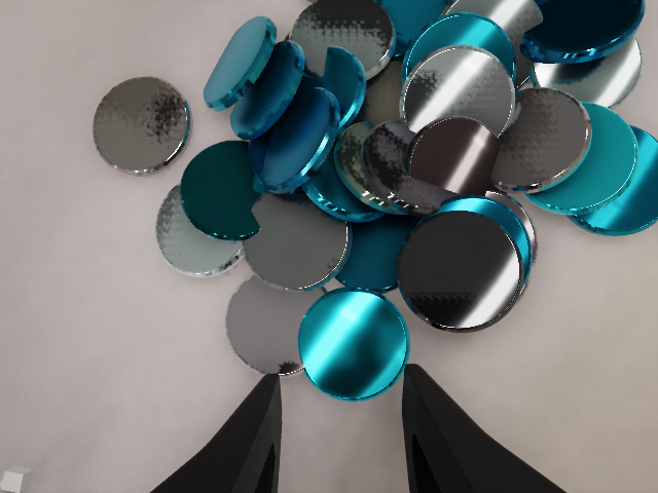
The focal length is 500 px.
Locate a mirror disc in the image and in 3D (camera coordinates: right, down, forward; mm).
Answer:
(349,346), at (5, 24, 118)

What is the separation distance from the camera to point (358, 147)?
0.389 feet

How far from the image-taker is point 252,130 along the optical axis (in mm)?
121

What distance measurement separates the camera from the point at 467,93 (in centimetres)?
11.9

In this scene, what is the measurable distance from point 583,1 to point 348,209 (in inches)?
2.93

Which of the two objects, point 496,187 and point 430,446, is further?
point 496,187

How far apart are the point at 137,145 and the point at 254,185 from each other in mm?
34

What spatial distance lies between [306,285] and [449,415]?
48 millimetres

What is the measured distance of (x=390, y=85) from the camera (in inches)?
4.94

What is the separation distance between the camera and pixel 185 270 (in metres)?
0.125

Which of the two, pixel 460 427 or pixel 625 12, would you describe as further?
pixel 625 12

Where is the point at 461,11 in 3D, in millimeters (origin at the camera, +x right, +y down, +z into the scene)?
(31, -56, 118)

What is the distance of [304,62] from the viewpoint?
12.4 cm

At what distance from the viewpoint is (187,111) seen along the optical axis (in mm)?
131

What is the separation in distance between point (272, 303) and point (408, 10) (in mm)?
81

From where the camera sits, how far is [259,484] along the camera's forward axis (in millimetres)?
99

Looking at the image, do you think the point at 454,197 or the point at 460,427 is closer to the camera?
the point at 460,427

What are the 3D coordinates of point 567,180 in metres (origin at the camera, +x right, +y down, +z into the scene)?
(0.055, -0.015, 0.116)
